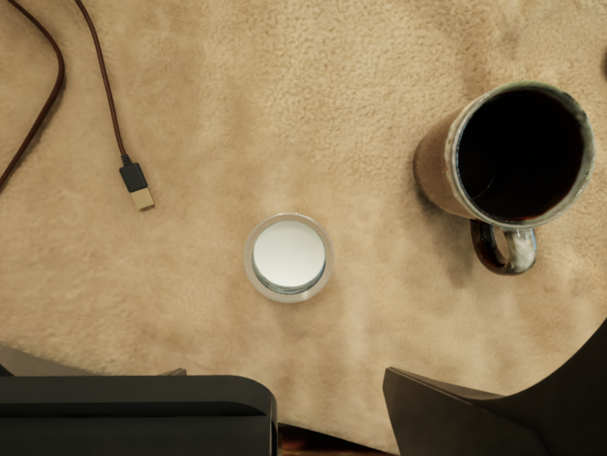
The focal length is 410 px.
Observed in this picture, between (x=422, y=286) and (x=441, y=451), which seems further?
(x=422, y=286)

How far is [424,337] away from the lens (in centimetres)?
30.3

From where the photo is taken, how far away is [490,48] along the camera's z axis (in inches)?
11.11

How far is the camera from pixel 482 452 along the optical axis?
8.5cm

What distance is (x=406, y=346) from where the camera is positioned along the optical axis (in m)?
0.303

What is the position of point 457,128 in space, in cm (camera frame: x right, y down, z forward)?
(7.7, -5.0, 20.6)

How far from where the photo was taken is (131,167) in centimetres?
27.8

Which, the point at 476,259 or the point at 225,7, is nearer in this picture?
the point at 225,7

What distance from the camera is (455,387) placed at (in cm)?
10.9

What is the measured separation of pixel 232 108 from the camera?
0.283 m

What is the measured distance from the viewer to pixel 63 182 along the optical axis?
11.22 inches

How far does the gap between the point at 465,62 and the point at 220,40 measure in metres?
0.169

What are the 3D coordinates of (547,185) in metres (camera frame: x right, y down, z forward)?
(0.139, -0.024, 0.234)

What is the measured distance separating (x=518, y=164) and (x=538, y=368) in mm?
157

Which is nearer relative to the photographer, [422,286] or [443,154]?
[443,154]

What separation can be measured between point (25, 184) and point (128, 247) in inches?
3.22

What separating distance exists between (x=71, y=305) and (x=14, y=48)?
7.01 inches
